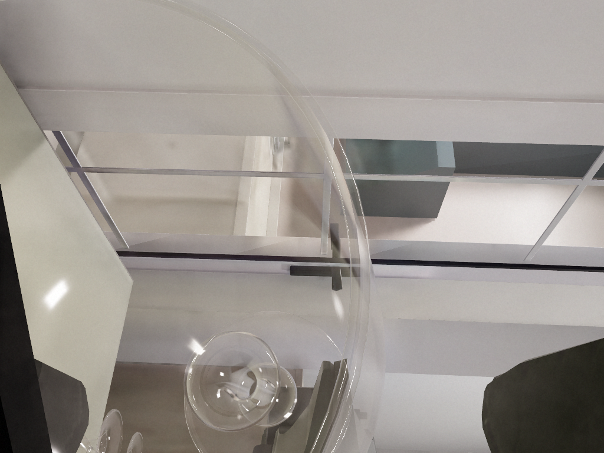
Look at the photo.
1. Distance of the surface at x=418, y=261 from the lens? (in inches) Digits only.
52.5
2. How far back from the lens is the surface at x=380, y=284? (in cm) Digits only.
145.1
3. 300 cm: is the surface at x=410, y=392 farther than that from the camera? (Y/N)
N
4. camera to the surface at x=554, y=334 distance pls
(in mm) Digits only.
1621
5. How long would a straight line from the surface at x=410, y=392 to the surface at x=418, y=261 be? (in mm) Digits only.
593
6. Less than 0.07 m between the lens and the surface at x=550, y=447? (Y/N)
N
